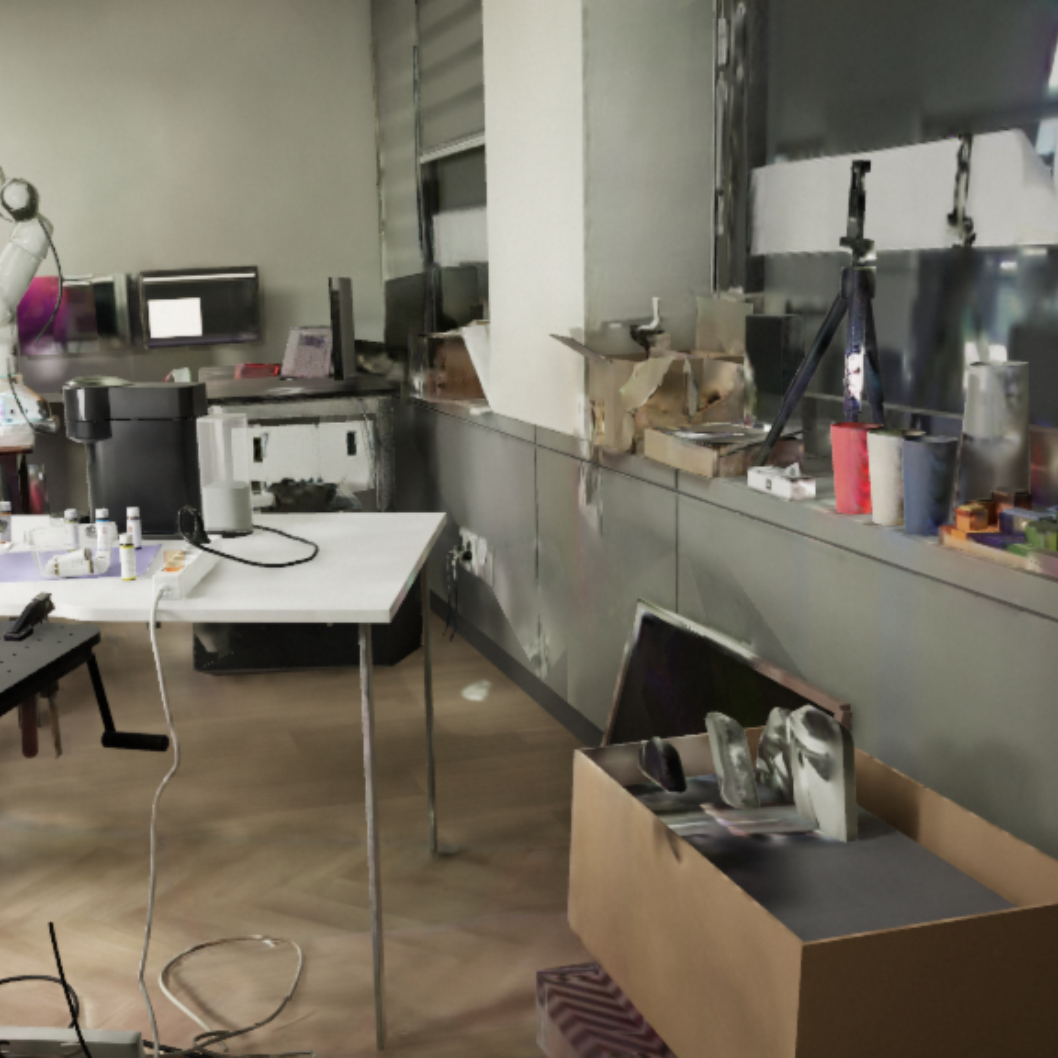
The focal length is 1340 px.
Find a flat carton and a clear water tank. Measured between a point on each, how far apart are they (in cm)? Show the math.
Flat carton: pixel (715, 460), depth ~ 266.6 cm
Clear water tank: pixel (237, 511), depth ~ 258.0 cm
Difference across the image ~ 94.5 cm
Depth difference = 266.6 - 258.0 = 8.6 cm
Straight-line distance = sqrt(difference across the image**2 + depth difference**2) = sqrt(94.5**2 + 8.6**2) = 94.9 cm
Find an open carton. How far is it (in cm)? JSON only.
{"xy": [629, 388], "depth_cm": 300.6}
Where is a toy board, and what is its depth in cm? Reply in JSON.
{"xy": [985, 546], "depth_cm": 189.6}
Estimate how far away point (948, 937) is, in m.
1.494
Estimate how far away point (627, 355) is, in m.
3.271
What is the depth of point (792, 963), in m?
1.470
